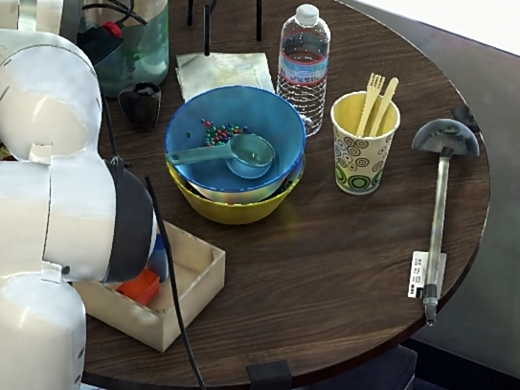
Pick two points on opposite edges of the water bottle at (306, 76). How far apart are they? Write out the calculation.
True size ≈ 6.3 cm
Endpoints: (277, 73), (326, 78)
Size in the image = √((326 - 277)² + (78 - 73)²) = 49 px
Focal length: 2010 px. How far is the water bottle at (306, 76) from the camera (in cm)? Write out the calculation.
Distance from the camera = focal length · true size / size in the image = 2010 · 6.3 / 49 = 258.4 cm
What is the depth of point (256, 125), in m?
2.586
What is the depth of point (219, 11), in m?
2.821
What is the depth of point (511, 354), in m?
3.604
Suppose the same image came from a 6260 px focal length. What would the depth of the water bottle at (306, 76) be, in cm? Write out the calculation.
Distance from the camera = focal length · true size / size in the image = 6260 · 6.3 / 49 = 804.9 cm
